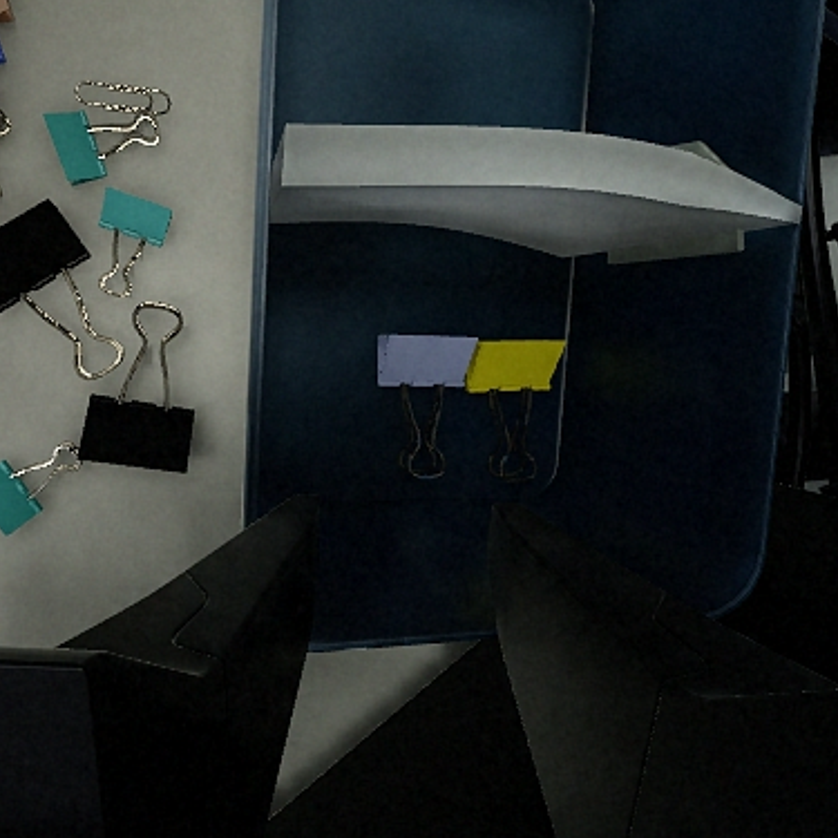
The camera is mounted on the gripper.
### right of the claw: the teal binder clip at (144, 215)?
nope

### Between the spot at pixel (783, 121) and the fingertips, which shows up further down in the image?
the fingertips

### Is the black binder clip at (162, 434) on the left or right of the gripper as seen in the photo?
left

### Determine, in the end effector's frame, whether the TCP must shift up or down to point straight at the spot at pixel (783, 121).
up

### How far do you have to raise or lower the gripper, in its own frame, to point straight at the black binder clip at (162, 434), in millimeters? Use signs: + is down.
26

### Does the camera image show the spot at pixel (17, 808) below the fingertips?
yep

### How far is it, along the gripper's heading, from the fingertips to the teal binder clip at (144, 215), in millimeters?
122

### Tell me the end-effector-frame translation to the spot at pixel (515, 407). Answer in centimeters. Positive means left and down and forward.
-5.0, 3.0, 14.6

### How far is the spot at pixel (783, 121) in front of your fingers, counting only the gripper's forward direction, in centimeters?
8.6

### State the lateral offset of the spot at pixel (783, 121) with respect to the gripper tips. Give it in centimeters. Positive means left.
-9.7

